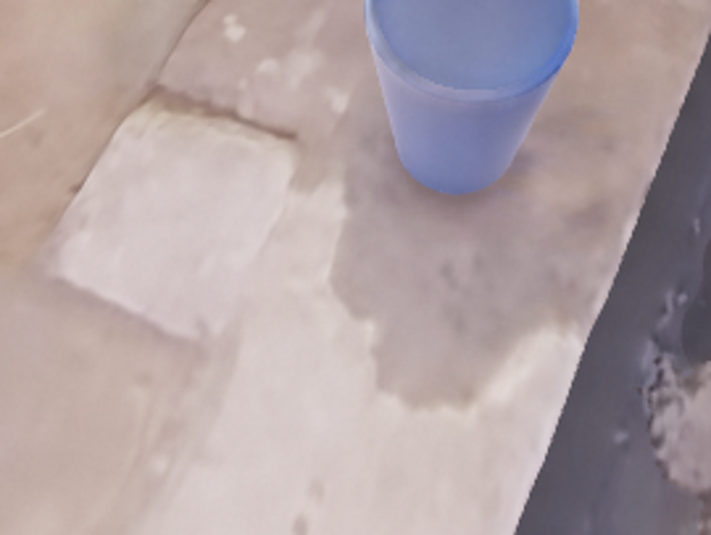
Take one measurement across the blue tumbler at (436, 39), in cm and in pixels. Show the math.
Real span ~ 7.2 cm
Endpoints: (363, 0), (544, 97)
Span in the image = sqrt((544 - 363)**2 + (97 - 0)**2) = 205 px
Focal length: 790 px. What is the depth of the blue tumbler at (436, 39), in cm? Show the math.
Distance = focal length * real span / span in the image = 790 * 7.2 / 205 = 27.7 cm
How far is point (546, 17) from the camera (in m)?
0.278
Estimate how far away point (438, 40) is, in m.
0.272
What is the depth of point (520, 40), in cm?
27.4
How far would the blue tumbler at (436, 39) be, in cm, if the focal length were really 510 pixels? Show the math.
Distance = focal length * real span / span in the image = 510 * 7.2 / 205 = 17.9 cm
